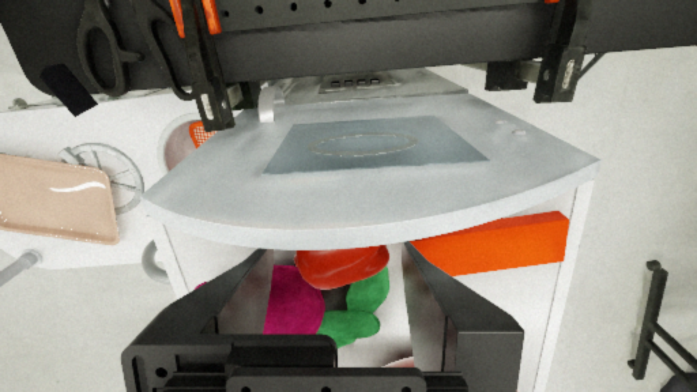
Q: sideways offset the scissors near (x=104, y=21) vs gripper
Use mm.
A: left: 179
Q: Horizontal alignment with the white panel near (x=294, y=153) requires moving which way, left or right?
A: left
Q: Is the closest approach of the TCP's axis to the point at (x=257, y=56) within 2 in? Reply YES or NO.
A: NO.
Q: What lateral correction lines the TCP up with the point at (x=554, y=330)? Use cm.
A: right: 15.0
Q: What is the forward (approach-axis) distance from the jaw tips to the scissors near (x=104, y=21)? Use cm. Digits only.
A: 11.8
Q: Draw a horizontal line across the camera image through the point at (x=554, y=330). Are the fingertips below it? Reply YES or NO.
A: NO.
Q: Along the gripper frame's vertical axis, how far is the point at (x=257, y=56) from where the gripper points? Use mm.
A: up: 114
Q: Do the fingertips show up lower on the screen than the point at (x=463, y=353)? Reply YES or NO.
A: NO.
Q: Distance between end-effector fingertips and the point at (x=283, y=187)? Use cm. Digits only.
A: 4.3
